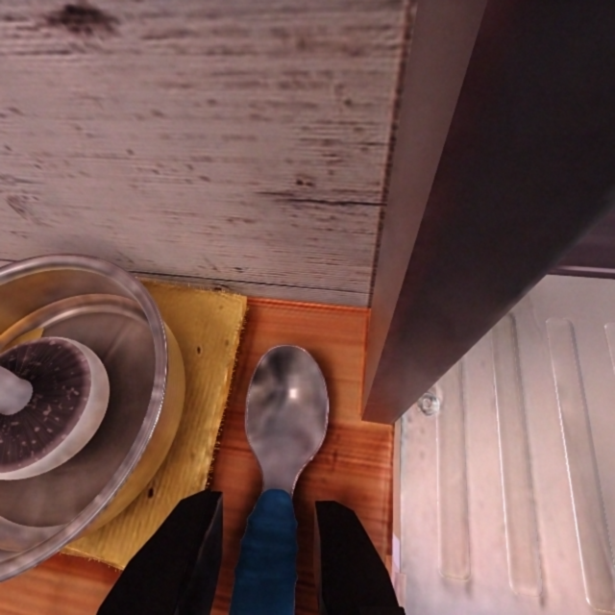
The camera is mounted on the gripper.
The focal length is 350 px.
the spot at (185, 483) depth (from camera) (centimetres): 11.9
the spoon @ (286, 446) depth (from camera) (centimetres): 12.7
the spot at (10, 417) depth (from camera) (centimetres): 10.7
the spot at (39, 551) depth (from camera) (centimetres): 8.9
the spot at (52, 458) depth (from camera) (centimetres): 10.6
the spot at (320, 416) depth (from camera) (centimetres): 12.8
